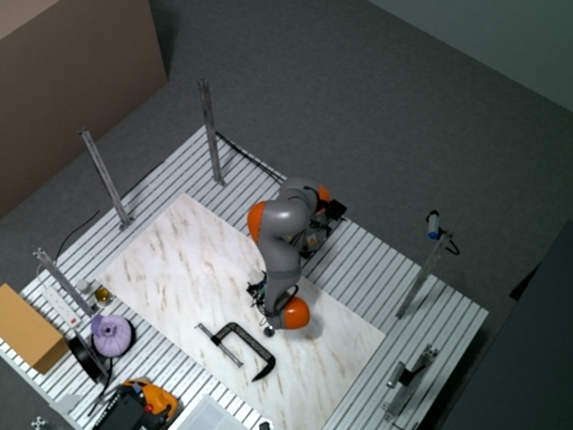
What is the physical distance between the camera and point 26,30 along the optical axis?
2.88 m

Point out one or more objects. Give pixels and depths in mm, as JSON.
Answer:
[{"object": "purple bag", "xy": [106, 345], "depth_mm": 2303}, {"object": "power strip", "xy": [52, 293], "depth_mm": 2466}, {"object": "carton", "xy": [50, 343], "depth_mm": 2240}]

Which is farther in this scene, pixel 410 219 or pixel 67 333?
pixel 410 219

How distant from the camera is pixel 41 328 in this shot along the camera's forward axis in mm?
2270

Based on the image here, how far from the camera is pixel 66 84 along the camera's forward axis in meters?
3.32

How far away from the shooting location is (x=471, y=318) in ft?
8.15

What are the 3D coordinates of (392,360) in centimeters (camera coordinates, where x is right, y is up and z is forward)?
(46.0, -63.1, 238.1)

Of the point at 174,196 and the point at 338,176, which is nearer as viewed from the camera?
the point at 174,196

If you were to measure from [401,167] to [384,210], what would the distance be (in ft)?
1.23

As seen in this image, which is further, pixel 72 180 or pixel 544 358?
pixel 72 180

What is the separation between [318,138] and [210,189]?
4.329 ft

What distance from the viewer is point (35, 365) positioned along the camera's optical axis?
7.254 ft

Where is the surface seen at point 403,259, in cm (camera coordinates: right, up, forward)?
(55.8, -21.2, 262.2)

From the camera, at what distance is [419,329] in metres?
2.45

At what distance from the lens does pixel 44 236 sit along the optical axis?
345.9cm

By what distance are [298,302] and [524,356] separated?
107.7 centimetres

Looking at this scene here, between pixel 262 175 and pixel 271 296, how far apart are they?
3.084 feet

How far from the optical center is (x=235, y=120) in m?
3.95
